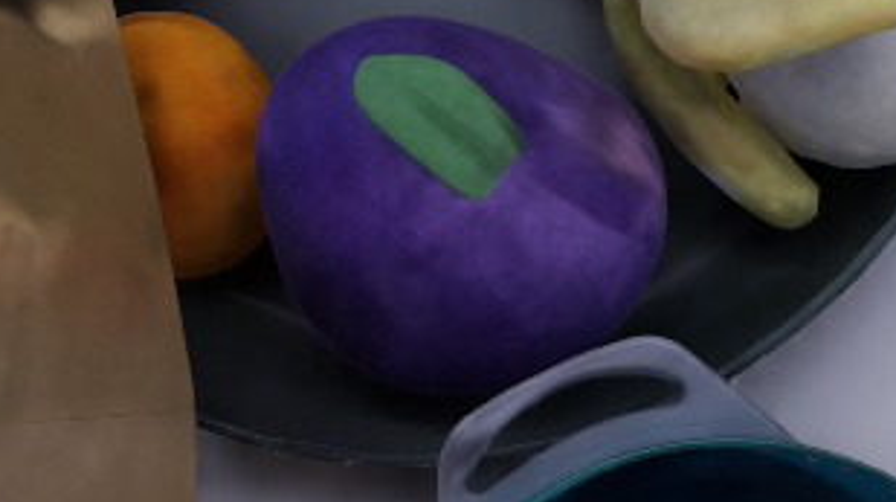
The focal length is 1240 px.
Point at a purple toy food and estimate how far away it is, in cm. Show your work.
Pixel: (485, 245)
Opposite edges: (260, 204), (666, 204)
Size in the image = 666 - 260 = 406 px
Actual size ≈ 7.4 cm
Depth = focal length * actual size / size in the image = 1240 * 7.4 / 406 = 22.6 cm
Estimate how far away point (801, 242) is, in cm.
27.1
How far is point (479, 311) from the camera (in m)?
0.220
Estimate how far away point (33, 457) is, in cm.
18.0
